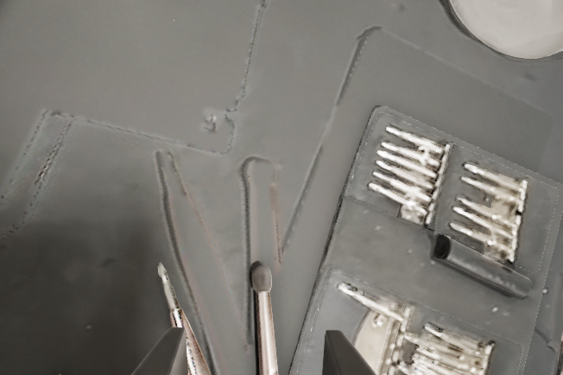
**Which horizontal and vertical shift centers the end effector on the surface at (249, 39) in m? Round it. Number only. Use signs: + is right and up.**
(+0.00, +0.02)

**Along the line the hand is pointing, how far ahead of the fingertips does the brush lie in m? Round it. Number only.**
0.08

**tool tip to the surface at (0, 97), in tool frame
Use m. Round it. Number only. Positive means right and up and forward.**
(-0.10, +0.01, +0.12)

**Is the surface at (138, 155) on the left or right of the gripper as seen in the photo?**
left

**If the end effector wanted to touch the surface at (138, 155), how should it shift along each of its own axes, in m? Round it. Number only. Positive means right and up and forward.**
(-0.05, -0.02, +0.12)

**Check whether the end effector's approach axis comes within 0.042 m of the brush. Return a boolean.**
false

